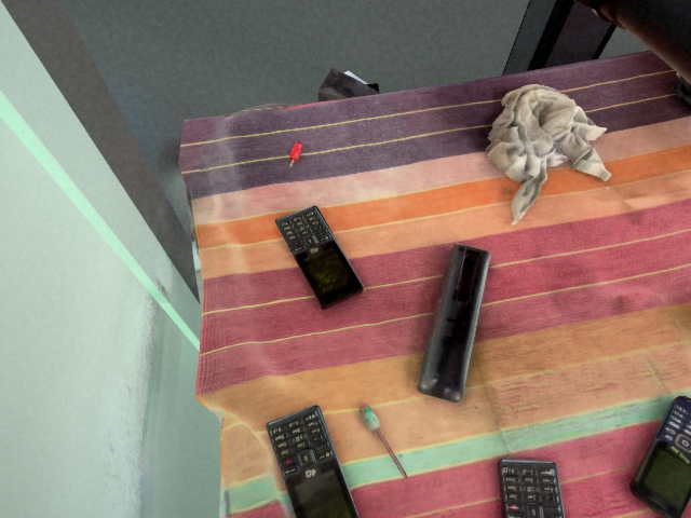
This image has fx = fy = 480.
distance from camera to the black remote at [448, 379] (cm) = 47.9
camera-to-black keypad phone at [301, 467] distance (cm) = 44.2
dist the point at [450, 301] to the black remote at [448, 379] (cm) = 8.3
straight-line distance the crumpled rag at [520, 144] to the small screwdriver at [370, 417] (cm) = 39.0
